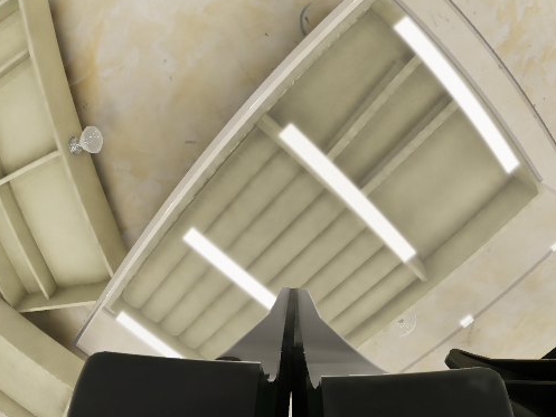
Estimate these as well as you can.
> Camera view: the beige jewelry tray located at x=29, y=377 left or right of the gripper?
Pretty sure it's left.
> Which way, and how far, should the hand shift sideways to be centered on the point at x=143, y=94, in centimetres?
From here, 9.9 cm left.
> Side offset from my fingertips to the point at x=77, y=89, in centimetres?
Maybe 15.1 cm left.
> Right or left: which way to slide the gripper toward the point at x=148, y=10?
Should be left.
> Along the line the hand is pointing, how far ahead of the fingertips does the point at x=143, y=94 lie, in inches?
Roughly 5.1 in.
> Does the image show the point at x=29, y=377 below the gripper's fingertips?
Yes.
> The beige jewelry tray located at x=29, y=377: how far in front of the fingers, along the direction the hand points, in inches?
0.3 in forward.
